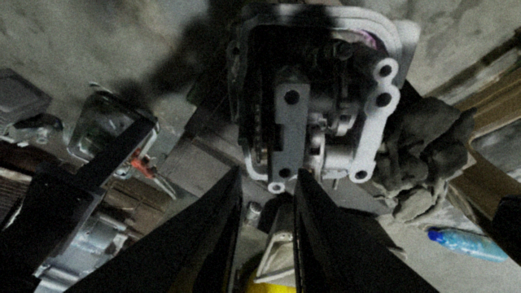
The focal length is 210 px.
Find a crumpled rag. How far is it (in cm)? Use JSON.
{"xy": [435, 137], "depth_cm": 21.4}
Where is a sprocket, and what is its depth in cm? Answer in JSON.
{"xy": [257, 116], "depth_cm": 12.9}
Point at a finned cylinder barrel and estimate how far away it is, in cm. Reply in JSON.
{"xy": [24, 123], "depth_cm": 54.2}
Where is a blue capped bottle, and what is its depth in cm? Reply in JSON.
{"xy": [460, 243], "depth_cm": 77.5}
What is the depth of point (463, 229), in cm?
84.2
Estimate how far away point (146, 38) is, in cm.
49.6
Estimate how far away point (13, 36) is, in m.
0.503
